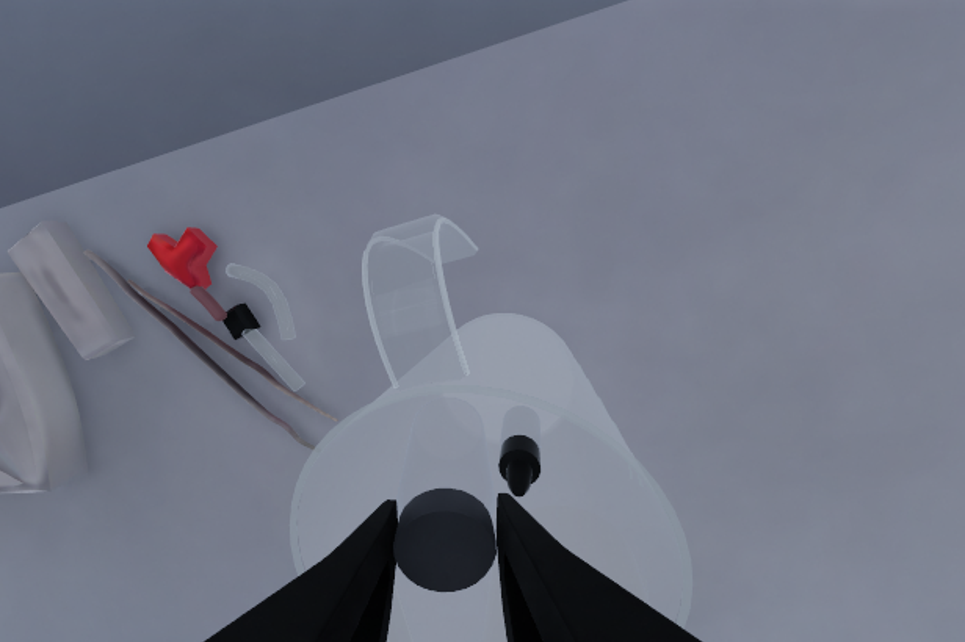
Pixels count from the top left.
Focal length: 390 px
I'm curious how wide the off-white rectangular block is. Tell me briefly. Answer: Measured across, the off-white rectangular block comes to 4 cm.
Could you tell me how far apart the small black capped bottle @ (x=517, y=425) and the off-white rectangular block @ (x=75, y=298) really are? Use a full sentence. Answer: The small black capped bottle @ (x=517, y=425) and the off-white rectangular block @ (x=75, y=298) are 28 cm apart.
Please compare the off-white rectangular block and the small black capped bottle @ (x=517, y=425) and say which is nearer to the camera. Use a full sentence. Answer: In this photo, of the off-white rectangular block and the small black capped bottle @ (x=517, y=425), the one closer to the camera is the small black capped bottle.
